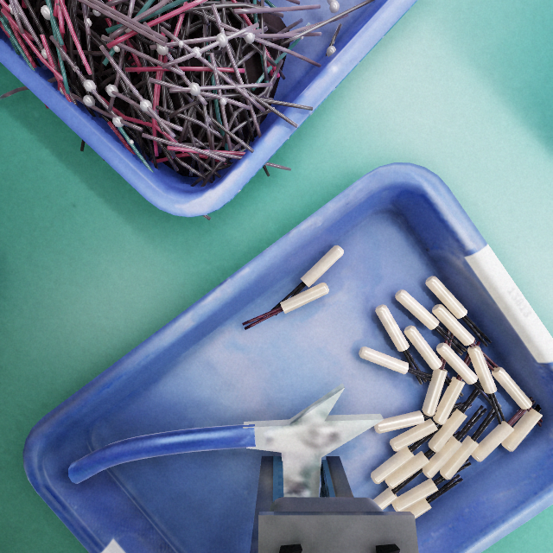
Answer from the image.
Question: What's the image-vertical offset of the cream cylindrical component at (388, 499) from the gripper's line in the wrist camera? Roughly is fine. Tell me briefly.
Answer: Estimate: 2 cm down.

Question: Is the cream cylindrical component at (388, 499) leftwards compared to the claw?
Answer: No

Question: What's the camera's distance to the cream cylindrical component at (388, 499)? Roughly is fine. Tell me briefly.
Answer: Somewhere near 16 cm.

